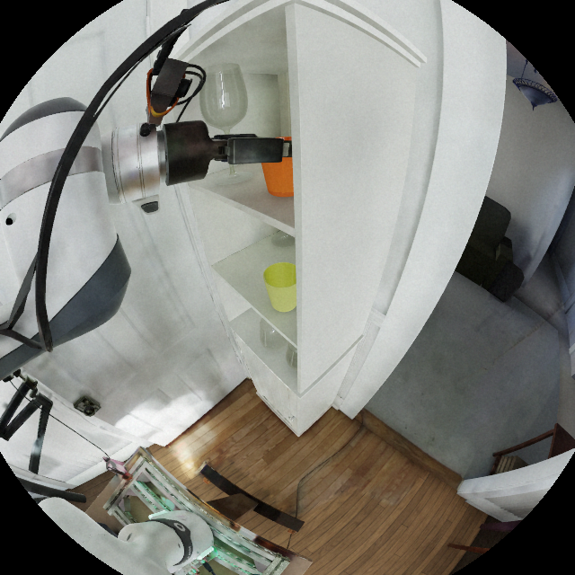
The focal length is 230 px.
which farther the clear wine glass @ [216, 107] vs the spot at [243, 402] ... the spot at [243, 402]
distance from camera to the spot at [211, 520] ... 33 cm
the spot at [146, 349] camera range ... 75 cm
